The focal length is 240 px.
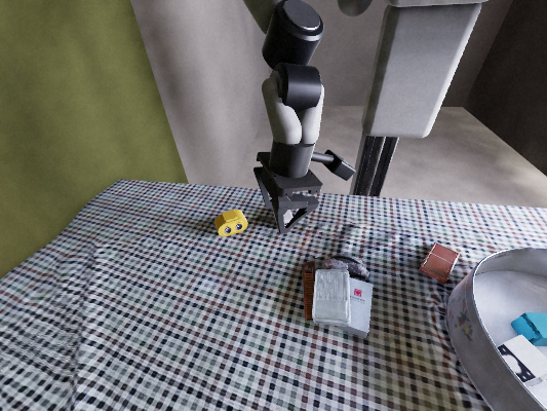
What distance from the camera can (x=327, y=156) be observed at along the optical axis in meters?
0.355

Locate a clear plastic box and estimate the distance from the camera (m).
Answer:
[333, 299], 0.355 m

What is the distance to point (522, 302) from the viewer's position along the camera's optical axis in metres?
0.373

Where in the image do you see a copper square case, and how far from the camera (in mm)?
[442, 264], 421 mm

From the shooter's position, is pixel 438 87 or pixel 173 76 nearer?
pixel 438 87

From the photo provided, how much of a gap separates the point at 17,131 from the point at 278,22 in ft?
1.730

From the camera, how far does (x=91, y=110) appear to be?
0.582 metres

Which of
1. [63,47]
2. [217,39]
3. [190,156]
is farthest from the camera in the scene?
[217,39]

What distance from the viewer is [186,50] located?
110.9 centimetres

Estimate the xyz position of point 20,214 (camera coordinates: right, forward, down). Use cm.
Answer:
(-49.2, 45.4, 1.7)

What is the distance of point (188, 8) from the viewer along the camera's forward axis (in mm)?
1099

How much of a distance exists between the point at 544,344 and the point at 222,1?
1956mm

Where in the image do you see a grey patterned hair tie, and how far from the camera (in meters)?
(356, 266), 0.411 meters

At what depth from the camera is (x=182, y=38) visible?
1.069 metres

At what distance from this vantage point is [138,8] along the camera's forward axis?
799 mm

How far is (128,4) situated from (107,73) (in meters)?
0.223

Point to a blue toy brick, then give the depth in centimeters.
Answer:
(544, 324), 31.9 centimeters

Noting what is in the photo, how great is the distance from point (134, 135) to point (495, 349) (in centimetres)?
92.9

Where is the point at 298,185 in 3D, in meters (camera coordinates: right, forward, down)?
(0.032, 0.312, -0.026)

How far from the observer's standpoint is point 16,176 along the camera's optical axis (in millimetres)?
442

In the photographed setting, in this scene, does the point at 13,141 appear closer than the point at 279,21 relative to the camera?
No
